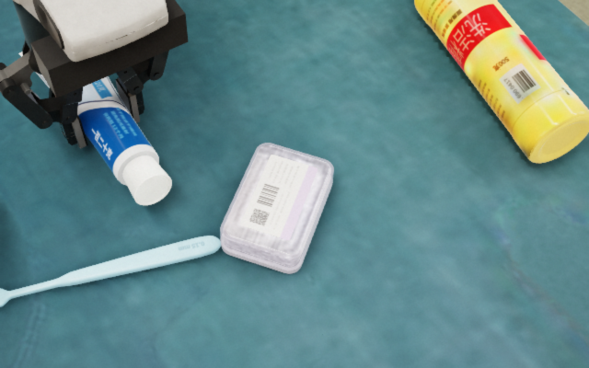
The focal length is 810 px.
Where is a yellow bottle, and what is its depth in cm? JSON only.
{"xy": [473, 33], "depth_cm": 68.1}
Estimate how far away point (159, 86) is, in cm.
70.2
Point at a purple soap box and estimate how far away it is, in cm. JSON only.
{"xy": [257, 212], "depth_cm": 60.5}
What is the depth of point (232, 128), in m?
0.680
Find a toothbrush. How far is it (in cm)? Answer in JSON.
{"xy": [131, 267], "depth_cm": 59.6}
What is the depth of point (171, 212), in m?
0.632
